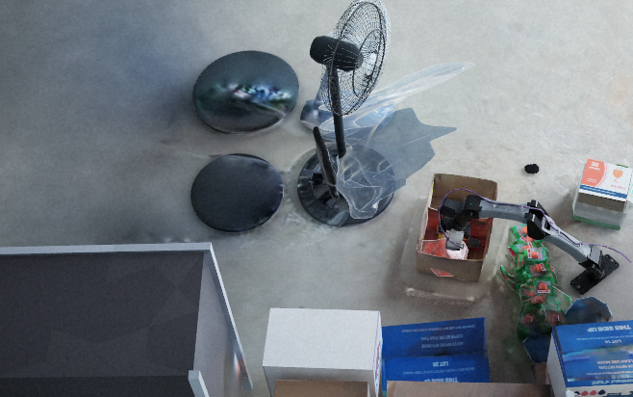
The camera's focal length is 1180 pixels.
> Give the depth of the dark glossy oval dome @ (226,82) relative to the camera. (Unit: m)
5.10 meters
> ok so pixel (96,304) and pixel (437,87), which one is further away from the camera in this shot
pixel (437,87)
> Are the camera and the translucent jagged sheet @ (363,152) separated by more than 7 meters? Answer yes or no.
no
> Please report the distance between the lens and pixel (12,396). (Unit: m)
3.44 meters
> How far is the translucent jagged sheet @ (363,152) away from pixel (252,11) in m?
1.24 meters
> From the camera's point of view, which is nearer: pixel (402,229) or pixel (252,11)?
pixel (402,229)
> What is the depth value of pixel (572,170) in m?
4.75 meters
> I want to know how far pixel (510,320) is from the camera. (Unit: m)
4.39 meters
